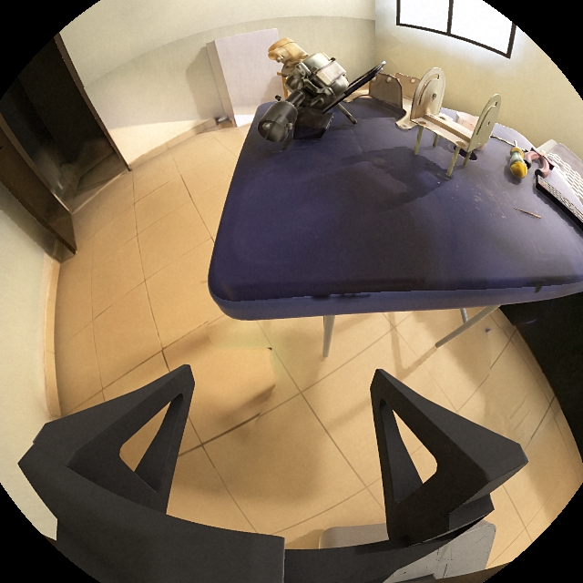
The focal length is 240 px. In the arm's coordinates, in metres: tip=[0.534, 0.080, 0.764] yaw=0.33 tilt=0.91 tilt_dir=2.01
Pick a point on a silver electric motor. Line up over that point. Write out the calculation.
Silver electric motor: pixel (321, 91)
Where the gripper would land: (313, 402)
Gap right in the picture ≈ 0.030 m
Gap up in the picture ≈ 0.304 m
Picture right, in the arm's axes = (cos(yaw), sin(yaw)) = (cos(0.33), sin(0.33)) = (0.946, 0.324)
Picture up, in the arm's axes = (-sin(yaw), cos(yaw)) = (-0.324, 0.946)
Move = gap right · picture right + gap up · picture up = 0.030 · (0.946, 0.324) + 0.304 · (-0.324, 0.946) = (-0.070, 0.297) m
Goal = tip + move = (0.534, 0.080) + (-0.070, 0.297) = (0.464, 0.377) m
Length of the move = √((-0.070)² + 0.297²) = 0.305 m
Already lined up (within 0.02 m)? 0.305 ≥ 0.02, so no
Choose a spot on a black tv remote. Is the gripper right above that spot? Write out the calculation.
Black tv remote: pixel (544, 189)
Where the gripper would land: (313, 402)
Gap right in the picture ≈ 0.373 m
Gap up in the picture ≈ 0.227 m
Picture right, in the arm's axes = (cos(yaw), sin(yaw)) = (cos(0.33), sin(0.33)) = (0.946, 0.324)
Picture up, in the arm's axes = (-sin(yaw), cos(yaw)) = (-0.324, 0.946)
Move = gap right · picture right + gap up · picture up = 0.373 · (0.946, 0.324) + 0.227 · (-0.324, 0.946) = (0.279, 0.336) m
Goal = tip + move = (0.534, 0.080) + (0.279, 0.336) = (0.813, 0.416) m
Length of the move = √(0.279² + 0.336²) = 0.437 m
Lined up (within 0.02 m)? 0.437 ≥ 0.02, so no
